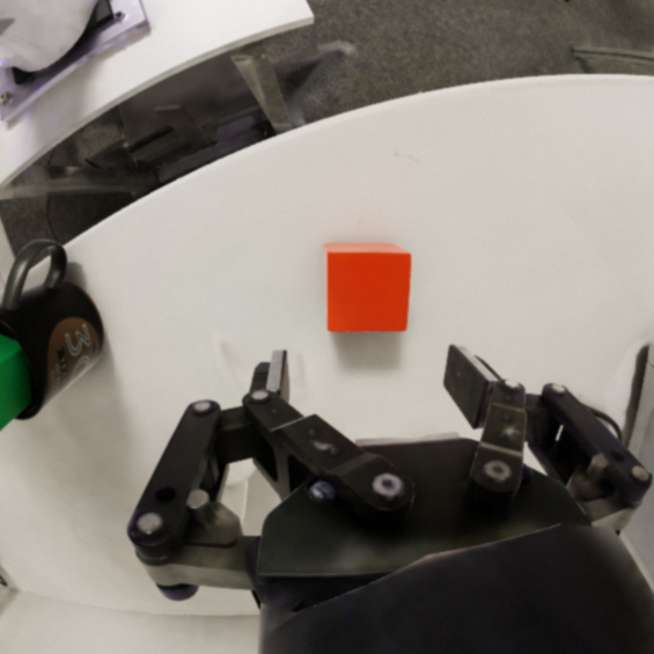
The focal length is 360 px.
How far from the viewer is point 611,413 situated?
0.32 meters

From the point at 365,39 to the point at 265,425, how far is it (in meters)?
1.25

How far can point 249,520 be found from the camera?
1.135 feet

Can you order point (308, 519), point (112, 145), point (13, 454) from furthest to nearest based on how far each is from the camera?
point (112, 145), point (13, 454), point (308, 519)

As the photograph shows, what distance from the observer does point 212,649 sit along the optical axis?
37.8cm

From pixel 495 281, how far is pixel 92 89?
493 millimetres

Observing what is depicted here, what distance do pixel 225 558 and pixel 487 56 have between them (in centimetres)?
142.3

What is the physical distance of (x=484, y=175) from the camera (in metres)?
0.23

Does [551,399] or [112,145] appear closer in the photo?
[551,399]

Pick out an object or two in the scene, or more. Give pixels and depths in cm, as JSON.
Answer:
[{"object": "black mug", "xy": [51, 331], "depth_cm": 19.6}, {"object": "red block", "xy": [382, 281], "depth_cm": 20.8}]

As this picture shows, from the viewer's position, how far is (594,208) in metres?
0.24

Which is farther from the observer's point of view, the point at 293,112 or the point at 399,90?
the point at 399,90

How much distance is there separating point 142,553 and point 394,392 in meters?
0.26

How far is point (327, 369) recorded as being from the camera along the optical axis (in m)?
0.28

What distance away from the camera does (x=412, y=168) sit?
232 mm

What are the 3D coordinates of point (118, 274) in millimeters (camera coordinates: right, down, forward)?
(-163, -43, 247)

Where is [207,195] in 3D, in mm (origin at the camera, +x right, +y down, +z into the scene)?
(-82, -94, 232)

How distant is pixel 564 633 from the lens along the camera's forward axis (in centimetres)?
2.1
